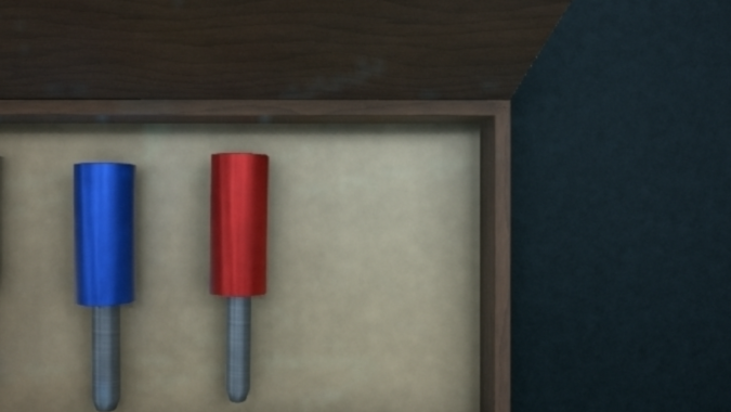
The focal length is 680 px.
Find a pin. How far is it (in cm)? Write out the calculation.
Position in the image: (107, 229)
Edges: (105, 162), (105, 411)
Span in pixels = 411 - 162 = 249 px
Actual span ≈ 8.0 cm
Distance from the camera = focal length × actual span / span in pixels = 680 × 8.0 / 249 = 21.8 cm
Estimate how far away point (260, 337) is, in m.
0.232
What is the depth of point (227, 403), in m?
0.231
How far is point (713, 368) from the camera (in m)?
0.235
